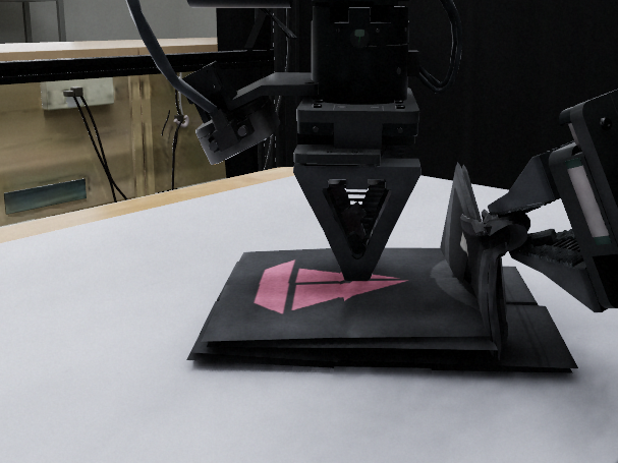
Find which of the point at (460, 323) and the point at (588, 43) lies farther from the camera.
the point at (588, 43)
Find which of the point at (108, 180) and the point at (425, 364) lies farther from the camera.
the point at (108, 180)
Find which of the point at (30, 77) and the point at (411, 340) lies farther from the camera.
the point at (30, 77)
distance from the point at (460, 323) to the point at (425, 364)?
2.9 centimeters
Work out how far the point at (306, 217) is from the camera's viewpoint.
69.4 centimeters
